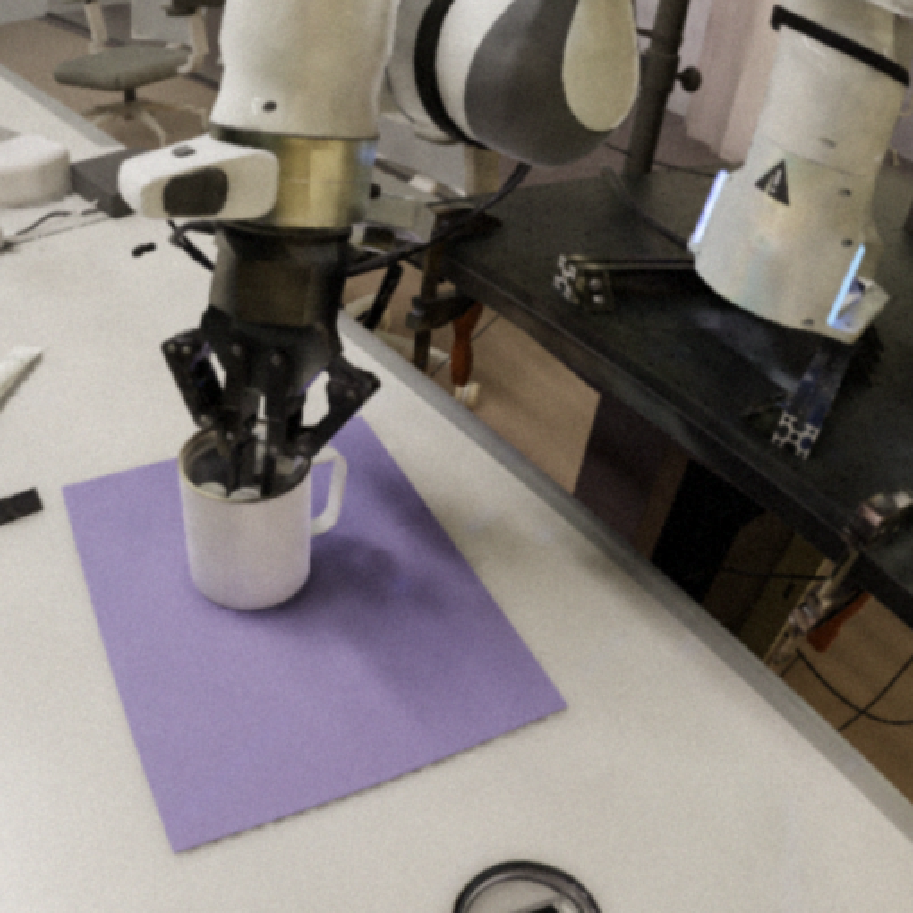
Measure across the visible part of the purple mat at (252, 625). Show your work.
Physical span ≈ 26.0 cm
Edge pixels: (113, 672), (463, 555)
Apparent span = √((463 - 113)² + (672 - 555)²) = 369 px
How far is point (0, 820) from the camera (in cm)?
45.1
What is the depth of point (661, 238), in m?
0.86
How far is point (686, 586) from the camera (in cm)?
113.8
